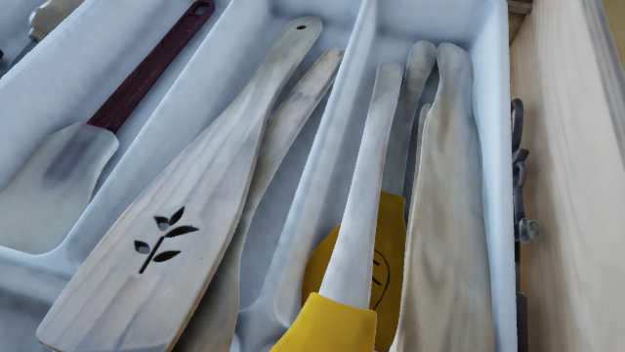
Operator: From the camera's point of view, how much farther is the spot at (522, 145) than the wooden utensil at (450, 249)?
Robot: 9.4 centimeters
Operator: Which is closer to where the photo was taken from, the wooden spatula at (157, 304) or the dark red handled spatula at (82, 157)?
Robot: the wooden spatula
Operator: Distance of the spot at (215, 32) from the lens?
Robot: 27.3 centimeters
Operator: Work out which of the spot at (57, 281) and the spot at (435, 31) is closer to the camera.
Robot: the spot at (57, 281)
